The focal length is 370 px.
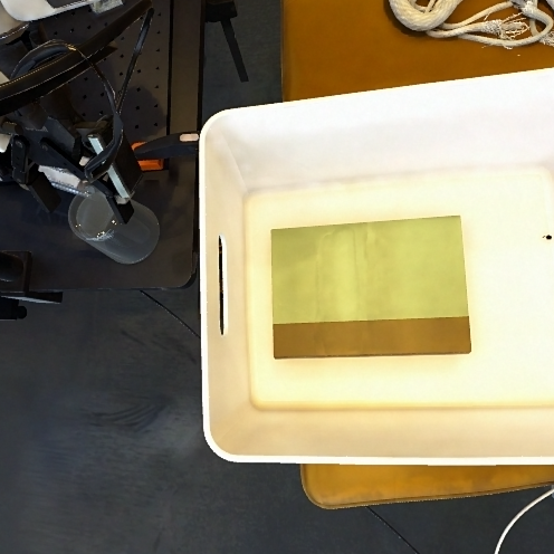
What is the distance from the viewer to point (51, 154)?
0.308m

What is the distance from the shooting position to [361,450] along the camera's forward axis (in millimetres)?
289

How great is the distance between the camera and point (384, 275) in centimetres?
40.9

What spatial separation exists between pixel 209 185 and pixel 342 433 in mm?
251

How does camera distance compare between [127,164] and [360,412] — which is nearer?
[127,164]

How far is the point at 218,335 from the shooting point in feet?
1.078

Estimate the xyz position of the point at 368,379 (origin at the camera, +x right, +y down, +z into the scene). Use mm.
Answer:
(104, 118, 428)

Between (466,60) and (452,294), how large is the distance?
0.986 feet

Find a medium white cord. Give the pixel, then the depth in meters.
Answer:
(527, 9), 0.496 meters

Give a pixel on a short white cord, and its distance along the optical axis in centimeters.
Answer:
[496,25], 49.2 centimeters

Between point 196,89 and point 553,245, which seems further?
point 196,89

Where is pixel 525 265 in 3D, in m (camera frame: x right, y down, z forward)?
(0.277, -0.012, 0.434)

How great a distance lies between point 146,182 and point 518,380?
489mm

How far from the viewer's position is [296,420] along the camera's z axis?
0.377 m

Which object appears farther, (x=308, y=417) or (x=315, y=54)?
(x=315, y=54)

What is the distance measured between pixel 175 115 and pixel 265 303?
10.40 inches

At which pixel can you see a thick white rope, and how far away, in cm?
(411, 13), 49.5 cm

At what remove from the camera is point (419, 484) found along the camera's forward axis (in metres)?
0.395

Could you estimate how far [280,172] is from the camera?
43.3 cm

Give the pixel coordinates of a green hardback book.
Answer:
[401, 278]

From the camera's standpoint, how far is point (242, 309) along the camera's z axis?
0.433 m
